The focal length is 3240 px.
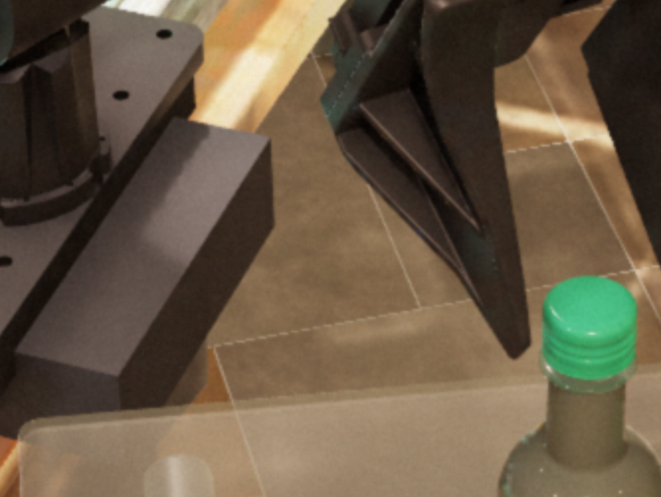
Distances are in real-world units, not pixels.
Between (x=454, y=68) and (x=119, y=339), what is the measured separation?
32.1 centimetres

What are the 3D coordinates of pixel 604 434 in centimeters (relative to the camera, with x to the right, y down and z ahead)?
(7.5, 5.1, 88.3)

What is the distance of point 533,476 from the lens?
89.5 cm

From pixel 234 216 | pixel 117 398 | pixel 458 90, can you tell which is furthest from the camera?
pixel 234 216

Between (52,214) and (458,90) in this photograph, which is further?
(52,214)

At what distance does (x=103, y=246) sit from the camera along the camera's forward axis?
45.00 inches

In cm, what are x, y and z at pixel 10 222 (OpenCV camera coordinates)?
(-11.0, -0.9, 111.7)

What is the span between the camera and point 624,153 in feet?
2.923

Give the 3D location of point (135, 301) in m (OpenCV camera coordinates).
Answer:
(-0.067, 0.018, 1.119)

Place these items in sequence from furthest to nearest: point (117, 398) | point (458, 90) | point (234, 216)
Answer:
1. point (234, 216)
2. point (117, 398)
3. point (458, 90)

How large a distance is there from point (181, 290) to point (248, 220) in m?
0.063

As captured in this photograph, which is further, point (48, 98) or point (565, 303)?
point (48, 98)

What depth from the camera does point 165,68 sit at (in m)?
1.188

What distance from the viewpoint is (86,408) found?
1.105m

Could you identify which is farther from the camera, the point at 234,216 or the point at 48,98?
the point at 234,216

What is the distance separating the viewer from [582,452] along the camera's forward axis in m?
0.886

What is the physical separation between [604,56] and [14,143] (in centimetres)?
28.1

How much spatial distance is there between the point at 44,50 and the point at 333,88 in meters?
0.252

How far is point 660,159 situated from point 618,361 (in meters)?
0.055

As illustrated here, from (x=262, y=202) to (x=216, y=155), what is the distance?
0.028m

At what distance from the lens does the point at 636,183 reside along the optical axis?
888mm

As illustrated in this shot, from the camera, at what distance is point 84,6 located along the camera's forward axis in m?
1.061

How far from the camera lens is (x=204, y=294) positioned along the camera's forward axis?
1156 mm
